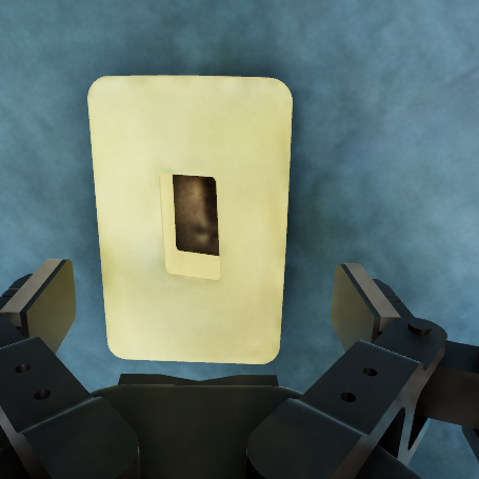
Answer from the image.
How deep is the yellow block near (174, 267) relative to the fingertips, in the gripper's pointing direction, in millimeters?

22

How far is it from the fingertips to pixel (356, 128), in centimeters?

9

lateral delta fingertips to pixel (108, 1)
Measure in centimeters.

left by 4

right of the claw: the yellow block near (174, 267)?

No

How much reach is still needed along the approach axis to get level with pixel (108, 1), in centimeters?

5

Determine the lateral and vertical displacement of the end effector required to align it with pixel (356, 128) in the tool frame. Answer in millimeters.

right by 60 and up by 46

